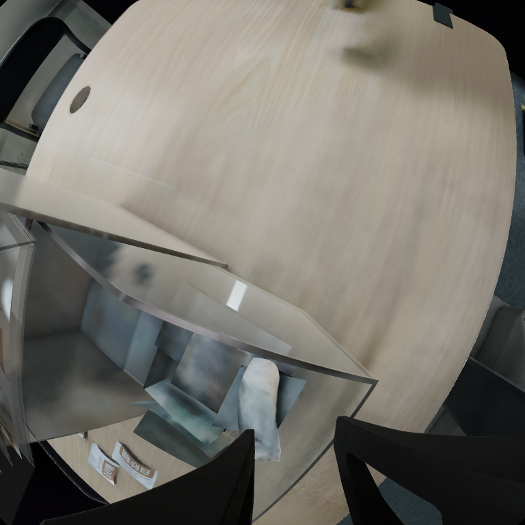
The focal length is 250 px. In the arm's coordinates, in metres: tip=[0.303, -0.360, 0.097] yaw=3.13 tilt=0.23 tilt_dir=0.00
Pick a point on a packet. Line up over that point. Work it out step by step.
Packet: pixel (264, 378)
Spot straight below the gripper: (305, 389)
Offset right in the picture ≈ -0.017 m
Offset up in the picture ≈ 0.013 m
Picture right, in the arm's axes = (cos(yaw), sin(yaw)) = (cos(3.13), sin(3.13)) = (-1.000, 0.012)
Picture up, in the arm's axes = (-sin(yaw), cos(yaw)) = (-0.012, -1.000)
Move = offset right × picture right + offset up × picture up = -0.017 × (-1.000, 0.012) + 0.013 × (-0.012, -1.000) = (0.017, -0.013) m
Target = tip + move = (0.303, -0.360) + (0.017, -0.013) = (0.320, -0.373) m
Distance to move = √(0.017² + (-0.013)²) = 0.021 m
Lined up before the move (within 0.02 m)? 0.021 ≥ 0.02, so no
